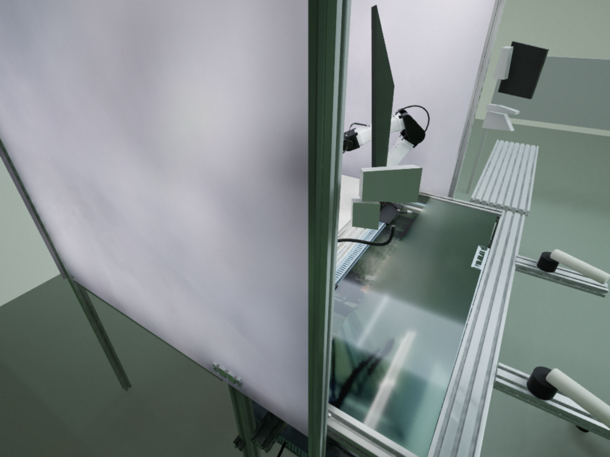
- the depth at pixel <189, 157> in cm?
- around 54.0 cm
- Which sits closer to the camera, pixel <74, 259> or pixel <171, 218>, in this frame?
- pixel <171, 218>
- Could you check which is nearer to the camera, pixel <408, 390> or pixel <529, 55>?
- pixel <408, 390>
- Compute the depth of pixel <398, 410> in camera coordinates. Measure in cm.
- around 76.7 cm
